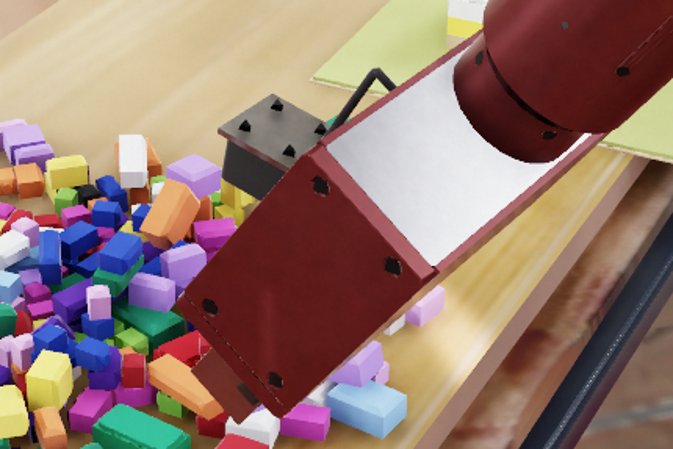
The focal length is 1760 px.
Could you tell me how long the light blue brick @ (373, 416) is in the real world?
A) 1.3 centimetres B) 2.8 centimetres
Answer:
B
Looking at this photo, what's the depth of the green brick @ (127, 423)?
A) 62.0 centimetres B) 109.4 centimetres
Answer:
A
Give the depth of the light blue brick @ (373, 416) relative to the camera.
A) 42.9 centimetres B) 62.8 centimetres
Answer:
B
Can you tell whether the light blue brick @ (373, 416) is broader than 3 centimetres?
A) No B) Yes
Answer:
A
